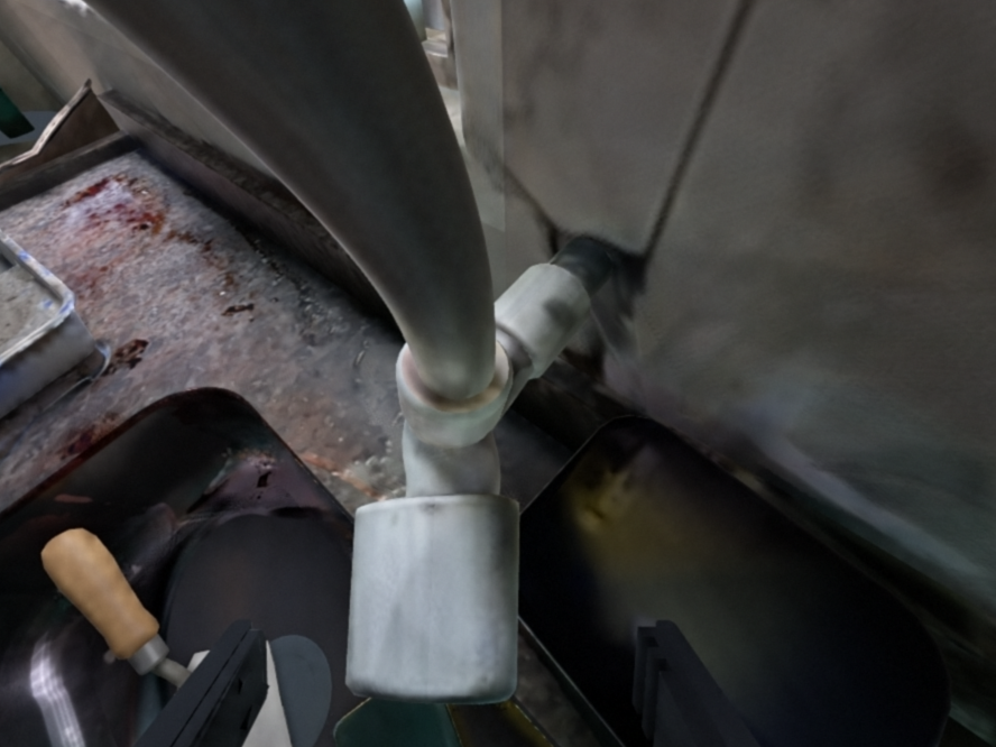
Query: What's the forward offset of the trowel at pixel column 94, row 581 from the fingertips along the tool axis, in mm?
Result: 188 millimetres
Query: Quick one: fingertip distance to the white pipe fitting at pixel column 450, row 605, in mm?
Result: 10 millimetres
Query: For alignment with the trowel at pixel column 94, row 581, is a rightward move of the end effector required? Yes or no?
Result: No
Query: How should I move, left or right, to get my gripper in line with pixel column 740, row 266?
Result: Right
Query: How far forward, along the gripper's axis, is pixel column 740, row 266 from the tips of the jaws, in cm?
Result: 6.3 centimetres
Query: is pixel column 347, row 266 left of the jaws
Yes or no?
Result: Yes
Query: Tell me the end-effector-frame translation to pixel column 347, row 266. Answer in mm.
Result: 104 millimetres to the left, 90 millimetres up and 269 millimetres forward
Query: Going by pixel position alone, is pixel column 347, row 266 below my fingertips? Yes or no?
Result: No
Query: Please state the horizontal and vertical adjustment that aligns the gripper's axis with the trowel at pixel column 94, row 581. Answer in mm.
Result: 274 millimetres to the left and 143 millimetres down
